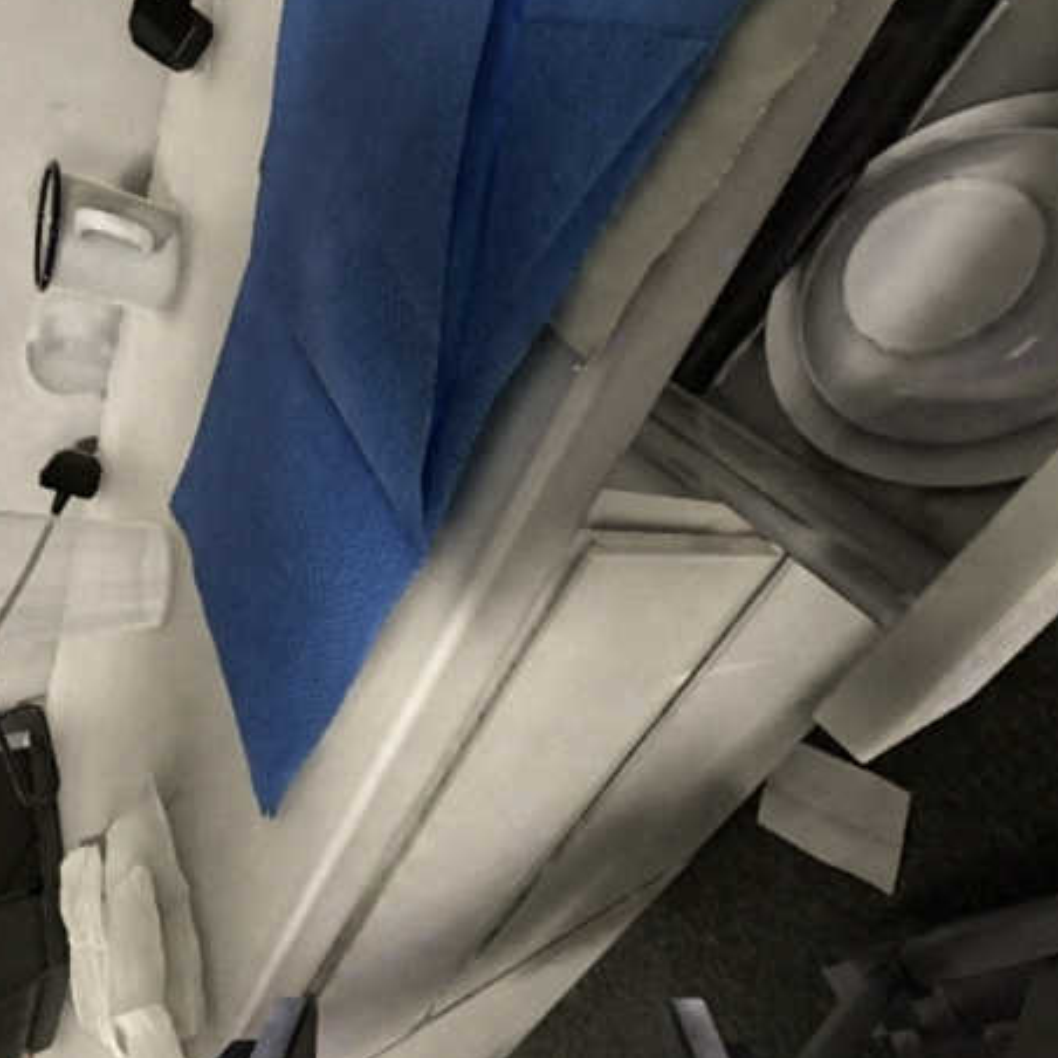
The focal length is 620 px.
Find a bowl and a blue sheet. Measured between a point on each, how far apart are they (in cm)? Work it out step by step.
Bowl: pixel (1005, 298), depth ~ 22.9 cm
Blue sheet: pixel (555, 22), depth ~ 17.9 cm
Offset across the image ~ 18.1 cm
Depth offset = 22.9 - 17.9 = 5.0 cm
Straight-line distance = sqrt(offset across the image**2 + depth offset**2) = sqrt(18.1**2 + 5.0**2) = 18.8 cm
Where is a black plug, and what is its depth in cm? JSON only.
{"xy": [165, 31], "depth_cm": 43.6}
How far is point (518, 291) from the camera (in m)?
0.185
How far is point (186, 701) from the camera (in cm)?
42.2
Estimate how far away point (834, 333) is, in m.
0.277
